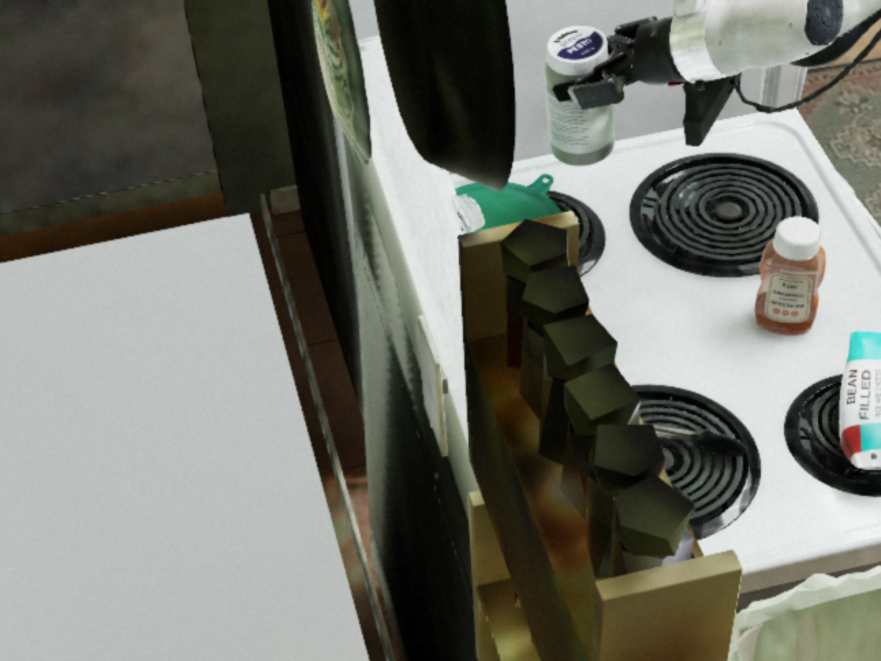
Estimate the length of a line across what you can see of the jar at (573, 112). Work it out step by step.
Actual size ≈ 8.1 cm
Edge pixels: (547, 114), (613, 109)
Apparent size = √((613 − 547)² + (114 − 109)²) = 66 px
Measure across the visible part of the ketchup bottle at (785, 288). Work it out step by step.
Actual size ≈ 6.8 cm
Edge pixels: (761, 285), (817, 292)
Apparent size = √((817 − 761)² + (292 − 285)²) = 56 px
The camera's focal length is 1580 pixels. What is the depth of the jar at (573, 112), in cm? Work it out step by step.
Distance from the camera = focal length × actual size ÷ apparent size = 1580 × 8.1 ÷ 66 = 193.9 cm
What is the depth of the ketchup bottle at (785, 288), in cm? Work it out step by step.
Distance from the camera = focal length × actual size ÷ apparent size = 1580 × 6.8 ÷ 56 = 191.9 cm
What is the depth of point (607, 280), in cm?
202.9
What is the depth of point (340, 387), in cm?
314.4
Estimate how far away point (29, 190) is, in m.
3.43
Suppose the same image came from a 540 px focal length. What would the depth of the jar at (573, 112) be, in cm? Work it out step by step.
Distance from the camera = focal length × actual size ÷ apparent size = 540 × 8.1 ÷ 66 = 66.3 cm
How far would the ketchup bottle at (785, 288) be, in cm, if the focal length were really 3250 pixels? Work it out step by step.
Distance from the camera = focal length × actual size ÷ apparent size = 3250 × 6.8 ÷ 56 = 394.6 cm
